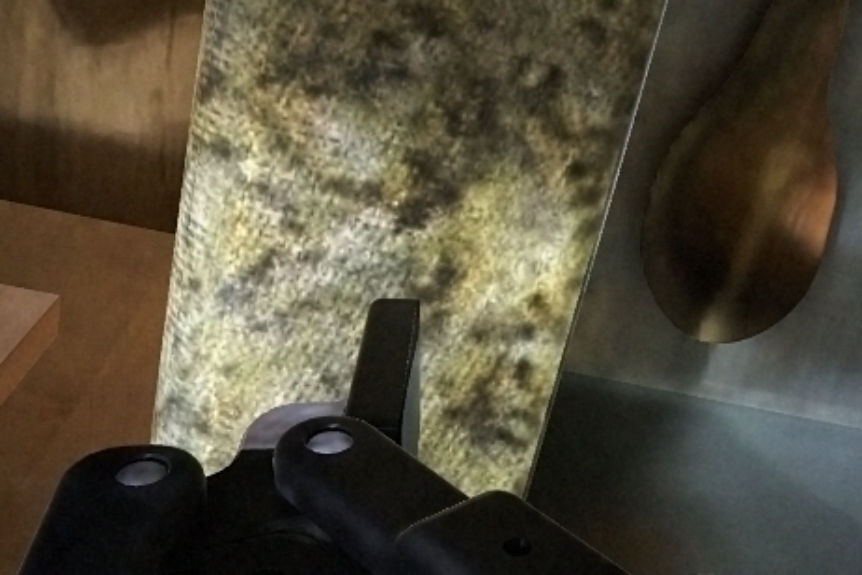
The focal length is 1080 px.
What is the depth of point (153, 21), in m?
1.056
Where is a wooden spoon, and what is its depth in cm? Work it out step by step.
Pixel: (732, 202)
Edges: (679, 134), (837, 174)
Span in pixels = sqrt((837 - 679)^2 + (174 - 134)^2) = 163 px
Physical span ≈ 5.9 cm
Distance from the camera = focal length * physical span / span in pixels = 1080 * 5.9 / 163 = 39.1 cm
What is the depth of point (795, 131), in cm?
37.7
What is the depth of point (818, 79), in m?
0.366
